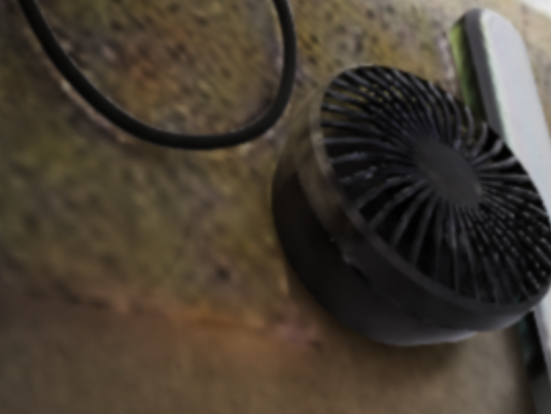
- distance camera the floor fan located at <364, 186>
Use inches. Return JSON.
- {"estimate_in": 33.7}
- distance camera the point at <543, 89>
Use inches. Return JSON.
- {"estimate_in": 45.1}
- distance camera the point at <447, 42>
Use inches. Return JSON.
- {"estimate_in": 43.1}
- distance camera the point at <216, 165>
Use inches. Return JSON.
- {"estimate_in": 34.2}
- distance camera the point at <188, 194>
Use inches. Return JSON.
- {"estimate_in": 33.1}
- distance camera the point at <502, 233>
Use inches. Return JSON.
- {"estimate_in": 33.8}
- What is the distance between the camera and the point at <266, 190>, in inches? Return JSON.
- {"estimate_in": 34.8}
